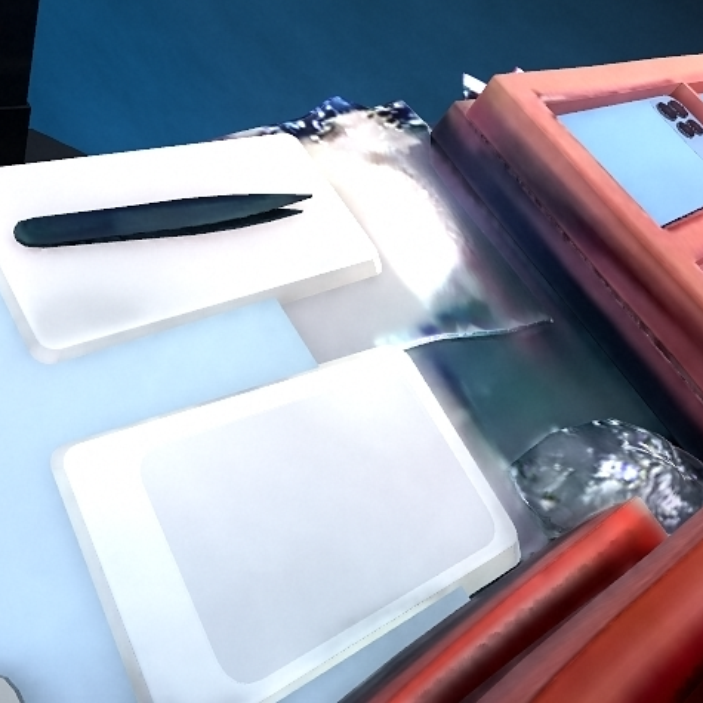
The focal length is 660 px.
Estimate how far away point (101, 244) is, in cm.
23.4
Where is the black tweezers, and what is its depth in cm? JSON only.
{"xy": [227, 218], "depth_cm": 25.4}
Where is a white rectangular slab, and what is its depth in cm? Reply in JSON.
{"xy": [268, 543], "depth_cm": 19.3}
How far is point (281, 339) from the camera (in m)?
0.249
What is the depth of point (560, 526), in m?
0.249
